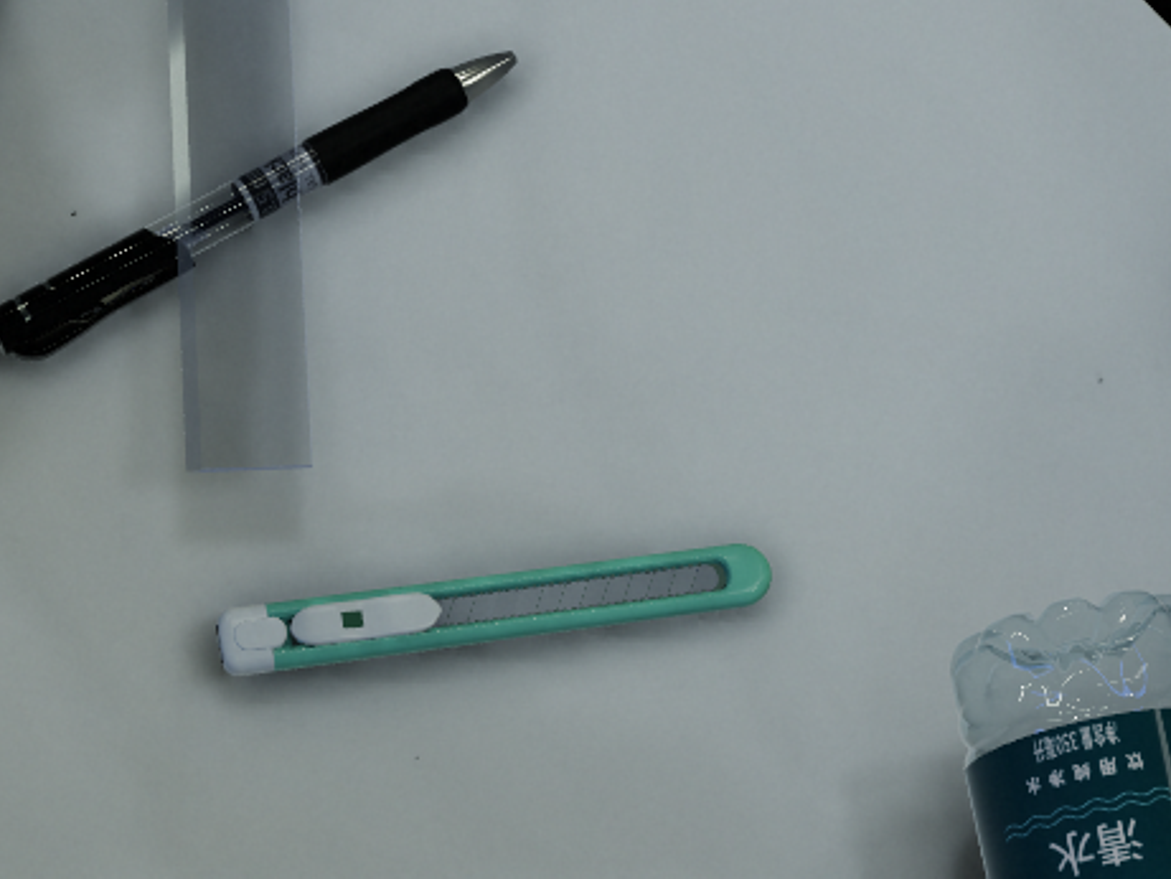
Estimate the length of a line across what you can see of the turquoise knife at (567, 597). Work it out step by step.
Real size ~ 12.6 cm
Opposite edges: (218, 644), (772, 570)
Size in the image = sqrt((772 - 218)**2 + (644 - 570)**2) = 559 px
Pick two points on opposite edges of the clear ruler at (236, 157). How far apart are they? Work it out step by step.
Real size ~ 2.8 cm
Opposite edges: (173, 160), (296, 155)
Size in the image = sqrt((296 - 173)**2 + (160 - 155)**2) = 123 px
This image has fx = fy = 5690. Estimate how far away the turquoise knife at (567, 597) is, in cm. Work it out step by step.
Distance from the camera = focal length * real size / size in the image = 5690 * 12.6 / 559 = 128.3 cm
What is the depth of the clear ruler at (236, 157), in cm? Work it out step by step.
Distance from the camera = focal length * real size / size in the image = 5690 * 2.8 / 123 = 129.5 cm
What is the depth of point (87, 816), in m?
1.266
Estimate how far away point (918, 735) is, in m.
1.286
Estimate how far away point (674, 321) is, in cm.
131.2
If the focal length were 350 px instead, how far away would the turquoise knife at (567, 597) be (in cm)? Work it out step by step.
Distance from the camera = focal length * real size / size in the image = 350 * 12.6 / 559 = 7.9 cm
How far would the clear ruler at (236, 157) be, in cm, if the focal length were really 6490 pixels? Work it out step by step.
Distance from the camera = focal length * real size / size in the image = 6490 * 2.8 / 123 = 147.7 cm
